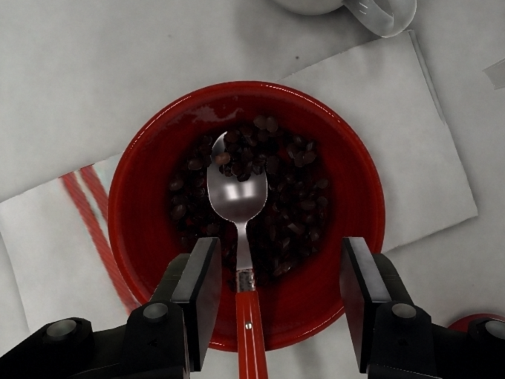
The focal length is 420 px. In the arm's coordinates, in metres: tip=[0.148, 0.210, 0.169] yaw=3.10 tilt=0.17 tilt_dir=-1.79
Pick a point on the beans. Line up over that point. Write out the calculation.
Beans: at (280, 265)
Where the gripper would land: (276, 188)
Error right in the picture: about 0.002 m
Error up in the picture: about -0.055 m
Picture right, in the arm's axes = (cos(yaw), sin(yaw)) = (cos(3.10), sin(3.10)) = (-0.999, 0.042)
Picture up, in the arm's axes = (-sin(yaw), cos(yaw)) = (-0.042, -0.999)
Move = error right * picture right + error up * picture up = 0.002 * (-0.999, 0.042) + (-0.055) * (-0.042, -0.999) = (0.000, 0.055) m
Target = tip + move = (0.148, 0.210) + (0.000, 0.055) = (0.148, 0.265) m
Distance to move = sqrt(0.000^2 + 0.055^2) = 0.055 m
Lined up before the move (within 0.02 m)? 0.055 >= 0.02, so no
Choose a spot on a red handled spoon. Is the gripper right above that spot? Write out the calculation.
Red handled spoon: at (226, 201)
Where the gripper would land: (276, 188)
Error right in the picture: about -0.036 m
Error up in the picture: about -0.010 m
Picture right, in the arm's axes = (cos(yaw), sin(yaw)) = (cos(3.10), sin(3.10)) = (-0.999, 0.042)
Picture up, in the arm's axes = (-sin(yaw), cos(yaw)) = (-0.042, -0.999)
Move = error right * picture right + error up * picture up = -0.036 * (-0.999, 0.042) + (-0.010) * (-0.042, -0.999) = (0.036, 0.008) m
Target = tip + move = (0.148, 0.210) + (0.036, 0.008) = (0.184, 0.218) m
Distance to move = sqrt(0.036^2 + 0.008^2) = 0.037 m
Lined up (within 0.02 m)? 0.037 >= 0.02, so no
